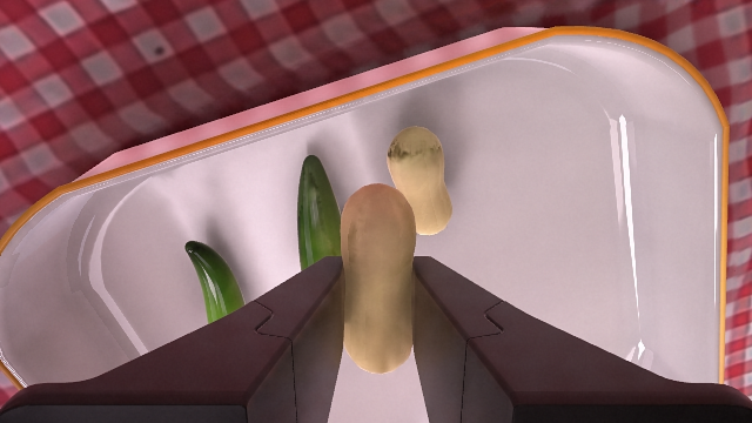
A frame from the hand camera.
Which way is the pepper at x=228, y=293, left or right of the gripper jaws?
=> Left, I think.
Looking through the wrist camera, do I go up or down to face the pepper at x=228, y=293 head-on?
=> Down from the camera's view.
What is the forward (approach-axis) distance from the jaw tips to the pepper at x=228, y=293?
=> Still 0.055m.
